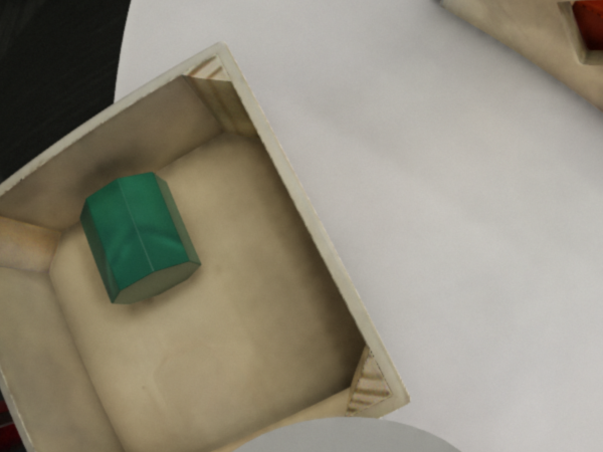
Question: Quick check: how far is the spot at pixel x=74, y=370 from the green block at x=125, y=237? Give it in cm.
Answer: 7.3

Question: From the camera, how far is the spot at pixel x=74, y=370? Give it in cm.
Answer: 19.3

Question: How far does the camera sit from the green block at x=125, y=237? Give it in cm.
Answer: 17.0

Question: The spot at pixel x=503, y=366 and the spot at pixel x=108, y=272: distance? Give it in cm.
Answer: 16.3

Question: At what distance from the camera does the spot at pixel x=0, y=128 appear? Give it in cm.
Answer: 112.6

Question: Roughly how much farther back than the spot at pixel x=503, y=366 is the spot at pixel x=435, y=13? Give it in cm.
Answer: 3.0

